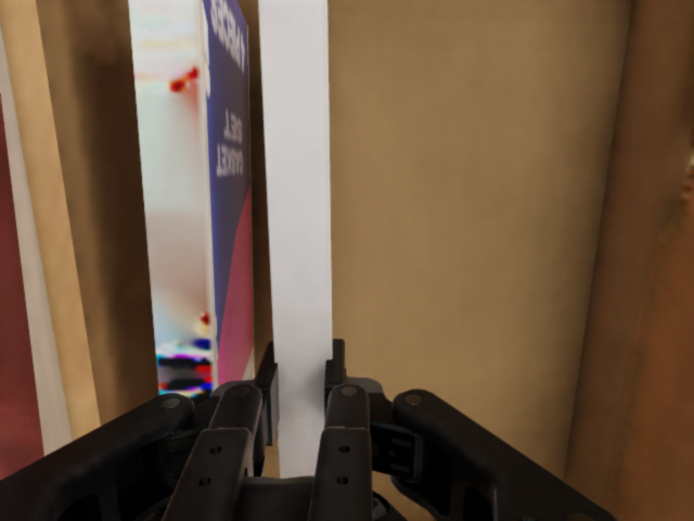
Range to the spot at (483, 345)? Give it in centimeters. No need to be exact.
Approx. 26 cm
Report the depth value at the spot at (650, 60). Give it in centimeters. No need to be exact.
Approx. 21 cm
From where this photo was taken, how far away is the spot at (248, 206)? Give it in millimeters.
Approx. 218 mm
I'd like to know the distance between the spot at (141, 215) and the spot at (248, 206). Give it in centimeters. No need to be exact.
Approx. 5 cm
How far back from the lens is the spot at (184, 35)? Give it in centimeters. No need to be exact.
Approx. 12 cm
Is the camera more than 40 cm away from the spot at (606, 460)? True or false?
False
